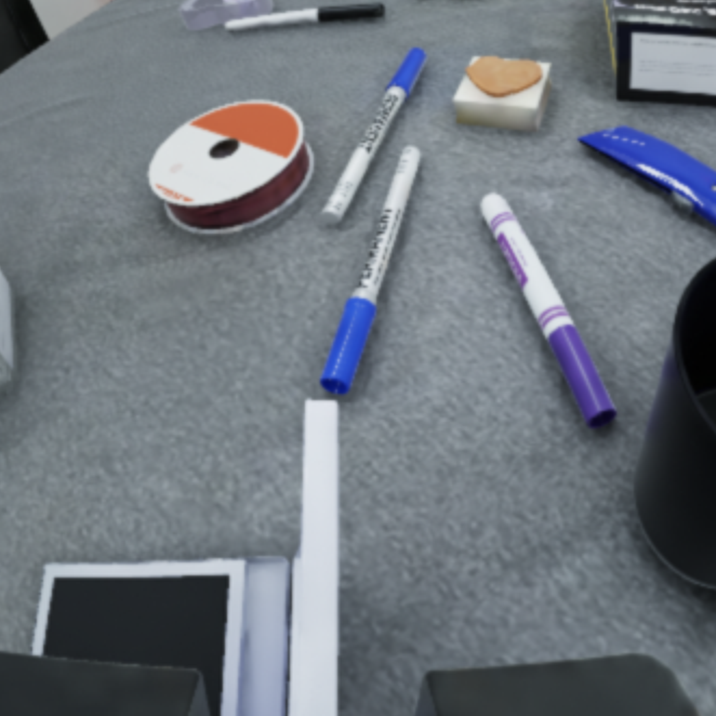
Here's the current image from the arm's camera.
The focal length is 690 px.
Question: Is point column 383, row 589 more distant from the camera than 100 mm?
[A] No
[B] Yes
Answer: [B] Yes

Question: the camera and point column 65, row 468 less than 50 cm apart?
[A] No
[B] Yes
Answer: [B] Yes

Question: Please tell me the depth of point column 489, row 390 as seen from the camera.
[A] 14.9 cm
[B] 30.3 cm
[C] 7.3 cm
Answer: [B] 30.3 cm

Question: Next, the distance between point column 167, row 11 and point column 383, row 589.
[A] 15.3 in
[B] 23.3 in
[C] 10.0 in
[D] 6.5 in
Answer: [B] 23.3 in

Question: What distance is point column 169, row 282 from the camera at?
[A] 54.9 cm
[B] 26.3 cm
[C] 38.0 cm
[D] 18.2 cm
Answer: [C] 38.0 cm

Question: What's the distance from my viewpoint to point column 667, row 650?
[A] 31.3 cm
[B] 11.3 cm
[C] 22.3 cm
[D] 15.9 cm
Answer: [C] 22.3 cm

